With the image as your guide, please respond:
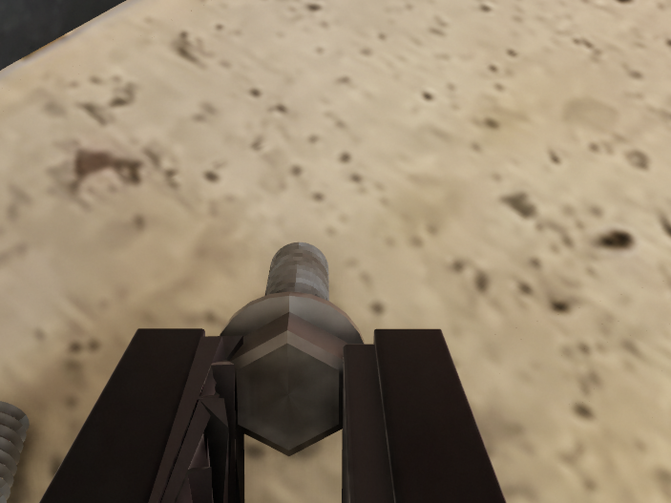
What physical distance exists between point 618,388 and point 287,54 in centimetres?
8.5

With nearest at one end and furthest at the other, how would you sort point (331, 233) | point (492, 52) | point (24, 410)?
point (24, 410) → point (331, 233) → point (492, 52)

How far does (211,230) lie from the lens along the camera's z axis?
136mm

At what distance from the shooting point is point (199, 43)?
16.7cm

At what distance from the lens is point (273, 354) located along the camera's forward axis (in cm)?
8.2

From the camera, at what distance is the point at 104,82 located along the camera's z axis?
159mm

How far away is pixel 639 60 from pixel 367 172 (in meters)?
0.059

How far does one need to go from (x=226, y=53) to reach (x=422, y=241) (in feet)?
0.187

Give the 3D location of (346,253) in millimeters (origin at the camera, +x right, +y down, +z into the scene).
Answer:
(2, 0, 134)

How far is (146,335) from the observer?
0.084 metres

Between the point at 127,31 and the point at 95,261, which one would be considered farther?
the point at 127,31

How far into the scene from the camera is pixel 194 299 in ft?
0.419

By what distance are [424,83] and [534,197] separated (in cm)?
3.2

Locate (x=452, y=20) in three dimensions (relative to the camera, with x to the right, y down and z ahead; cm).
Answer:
(2.3, -4.5, 17.3)

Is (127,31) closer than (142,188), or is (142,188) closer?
(142,188)

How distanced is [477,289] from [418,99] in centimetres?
4.3

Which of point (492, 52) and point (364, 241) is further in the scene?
point (492, 52)

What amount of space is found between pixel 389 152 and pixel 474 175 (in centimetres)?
1.5

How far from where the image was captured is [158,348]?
0.268 ft

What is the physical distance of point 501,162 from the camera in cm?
14.7

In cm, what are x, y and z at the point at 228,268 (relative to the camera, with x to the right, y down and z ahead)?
(-1.6, 0.2, 13.1)

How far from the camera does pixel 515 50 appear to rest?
0.167m

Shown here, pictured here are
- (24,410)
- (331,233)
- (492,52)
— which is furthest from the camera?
(492,52)
